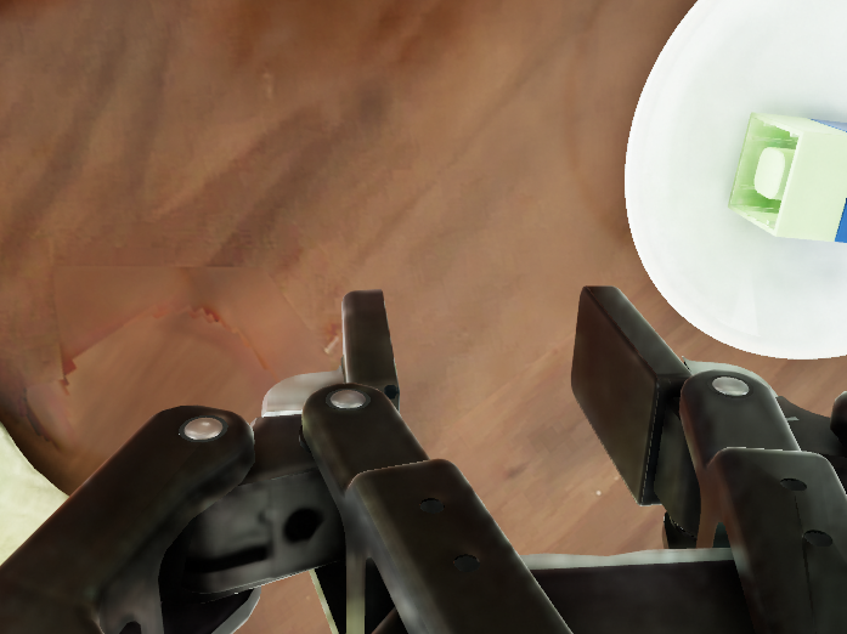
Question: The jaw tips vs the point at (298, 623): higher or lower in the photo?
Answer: higher

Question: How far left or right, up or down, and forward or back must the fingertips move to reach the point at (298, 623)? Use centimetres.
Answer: left 3.8; down 19.1; forward 14.1

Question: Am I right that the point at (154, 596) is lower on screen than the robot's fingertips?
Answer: yes

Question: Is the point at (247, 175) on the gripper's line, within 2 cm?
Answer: no

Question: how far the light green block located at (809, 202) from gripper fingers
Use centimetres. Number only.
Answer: 15.4

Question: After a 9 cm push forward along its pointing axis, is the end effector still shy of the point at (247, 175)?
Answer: yes

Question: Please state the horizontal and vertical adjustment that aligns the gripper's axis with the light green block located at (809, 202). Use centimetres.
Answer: right 11.6; down 1.1

